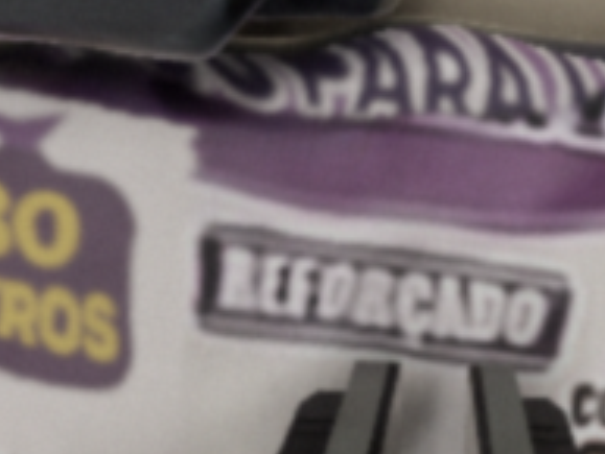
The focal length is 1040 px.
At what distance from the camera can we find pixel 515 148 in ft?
0.519

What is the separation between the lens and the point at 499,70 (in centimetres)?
16.0

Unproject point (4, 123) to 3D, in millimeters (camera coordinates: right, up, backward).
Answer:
(-44, 15, -166)

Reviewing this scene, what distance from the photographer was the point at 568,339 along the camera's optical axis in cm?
15.9

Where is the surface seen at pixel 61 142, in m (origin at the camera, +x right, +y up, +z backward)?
(-0.035, 0.012, -0.165)

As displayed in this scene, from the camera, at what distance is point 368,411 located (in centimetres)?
13.4

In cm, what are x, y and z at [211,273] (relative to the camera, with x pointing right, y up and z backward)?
(-1.3, -0.7, -16.2)

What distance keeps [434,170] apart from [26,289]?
0.064m

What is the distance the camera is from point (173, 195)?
0.163 meters

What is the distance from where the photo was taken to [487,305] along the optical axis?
160 mm

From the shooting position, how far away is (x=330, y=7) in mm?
156

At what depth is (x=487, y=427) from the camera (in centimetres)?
12.8

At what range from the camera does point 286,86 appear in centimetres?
16.1
